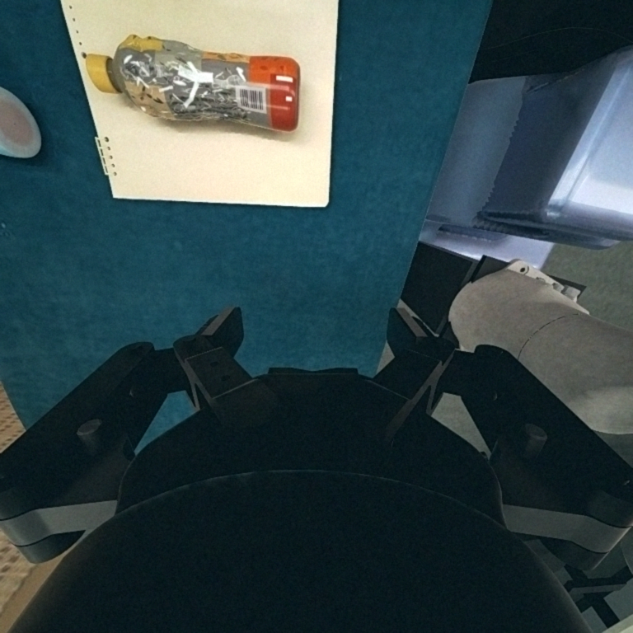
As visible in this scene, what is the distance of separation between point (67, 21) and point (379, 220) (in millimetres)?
417

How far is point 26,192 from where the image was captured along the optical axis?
1.120 feet

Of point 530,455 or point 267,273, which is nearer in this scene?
point 530,455

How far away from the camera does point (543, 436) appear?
0.198ft

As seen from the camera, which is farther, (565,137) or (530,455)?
(565,137)

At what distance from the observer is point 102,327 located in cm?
43.1

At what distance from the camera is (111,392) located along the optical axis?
7.4 cm

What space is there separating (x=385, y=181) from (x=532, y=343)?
0.933ft

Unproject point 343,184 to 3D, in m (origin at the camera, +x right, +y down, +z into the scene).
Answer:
(0.038, -0.188, 0.357)

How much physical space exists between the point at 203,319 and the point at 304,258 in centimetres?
20.4

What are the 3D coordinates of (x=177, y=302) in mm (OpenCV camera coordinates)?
(-232, -23, 419)

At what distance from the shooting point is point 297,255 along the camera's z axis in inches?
15.59

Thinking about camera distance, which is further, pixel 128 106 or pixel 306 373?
pixel 128 106

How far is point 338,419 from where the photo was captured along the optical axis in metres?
0.065

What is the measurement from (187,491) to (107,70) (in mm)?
409

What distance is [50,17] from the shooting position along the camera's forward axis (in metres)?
0.274

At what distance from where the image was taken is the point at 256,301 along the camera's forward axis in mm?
425
